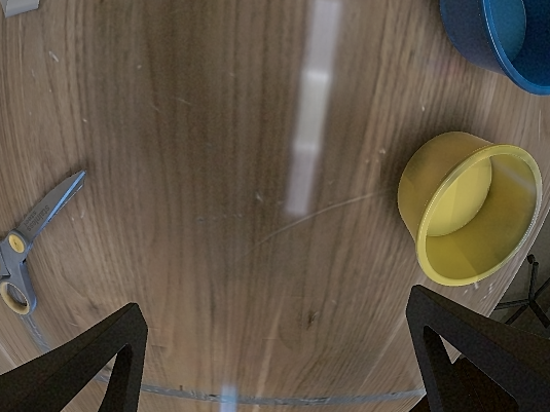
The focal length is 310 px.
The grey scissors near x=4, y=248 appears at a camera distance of 6.7 inches.
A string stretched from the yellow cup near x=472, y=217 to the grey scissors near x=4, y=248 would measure 13.4 inches.
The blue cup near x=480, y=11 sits 3.4 inches from the camera.
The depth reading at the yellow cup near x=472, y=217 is 7.1 inches.
